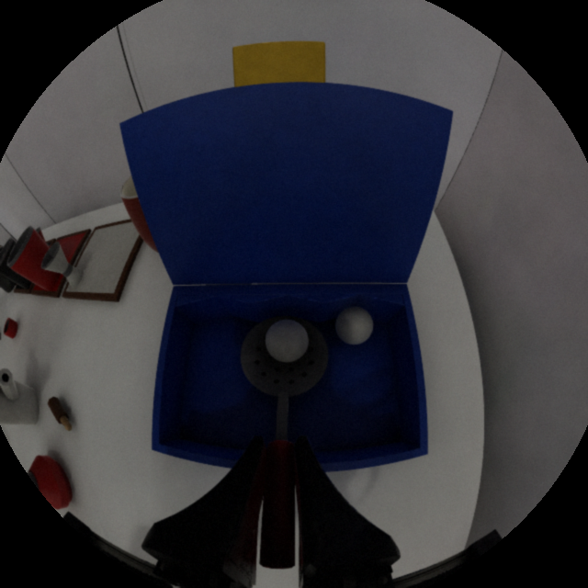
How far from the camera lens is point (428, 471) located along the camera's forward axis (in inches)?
4.65

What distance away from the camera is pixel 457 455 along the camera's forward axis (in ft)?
0.396

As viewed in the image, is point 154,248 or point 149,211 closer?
point 149,211

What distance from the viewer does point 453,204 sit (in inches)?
9.42

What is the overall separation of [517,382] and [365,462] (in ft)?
0.589

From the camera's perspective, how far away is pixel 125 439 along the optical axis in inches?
5.15

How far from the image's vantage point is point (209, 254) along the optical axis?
13.0cm

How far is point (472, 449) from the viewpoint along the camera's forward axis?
0.393 ft

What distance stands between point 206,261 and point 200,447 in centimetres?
12.3

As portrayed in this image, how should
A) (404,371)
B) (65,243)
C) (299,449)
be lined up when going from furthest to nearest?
(65,243), (404,371), (299,449)

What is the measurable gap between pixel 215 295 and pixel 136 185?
0.089 meters

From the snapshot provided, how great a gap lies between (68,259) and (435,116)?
0.468 m

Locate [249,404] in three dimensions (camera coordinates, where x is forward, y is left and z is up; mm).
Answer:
(140, 31, -78)

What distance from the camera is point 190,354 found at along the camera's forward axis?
0.526ft

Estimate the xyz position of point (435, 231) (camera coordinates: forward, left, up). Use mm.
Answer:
(233, -178, 79)

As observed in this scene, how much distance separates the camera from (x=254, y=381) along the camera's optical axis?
13.0 cm

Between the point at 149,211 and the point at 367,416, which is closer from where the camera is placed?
the point at 149,211

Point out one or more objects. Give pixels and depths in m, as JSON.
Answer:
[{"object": "pale grey ball", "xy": [353, 319], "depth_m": 0.145}, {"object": "white mat", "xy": [107, 252], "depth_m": 0.223}, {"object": "red tin", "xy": [50, 279], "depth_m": 0.192}, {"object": "white jigger", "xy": [73, 276], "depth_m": 0.194}]
